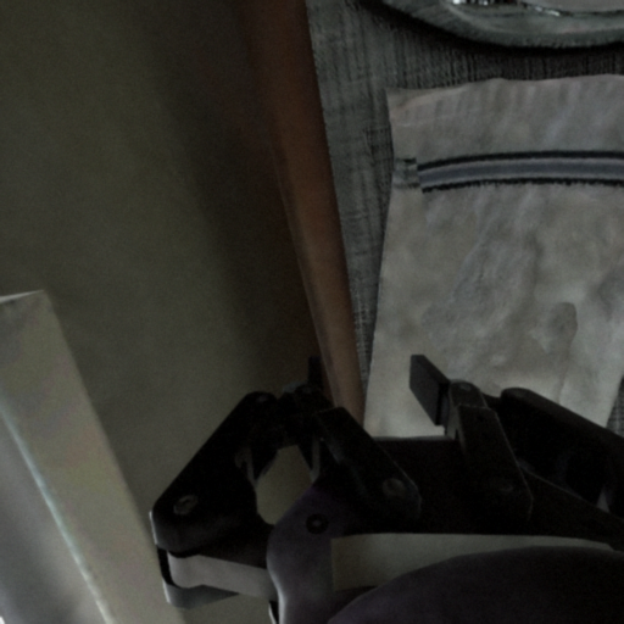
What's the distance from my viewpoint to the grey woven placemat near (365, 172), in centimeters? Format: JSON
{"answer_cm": 17.6}

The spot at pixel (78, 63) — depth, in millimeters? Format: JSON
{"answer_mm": 140}

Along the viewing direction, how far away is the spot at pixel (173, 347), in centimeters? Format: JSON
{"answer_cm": 16.8}

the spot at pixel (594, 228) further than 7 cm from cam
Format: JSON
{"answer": true}

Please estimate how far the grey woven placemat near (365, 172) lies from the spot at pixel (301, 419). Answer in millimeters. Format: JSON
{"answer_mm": 149}

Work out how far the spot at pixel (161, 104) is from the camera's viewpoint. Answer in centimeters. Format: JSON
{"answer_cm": 20.4}

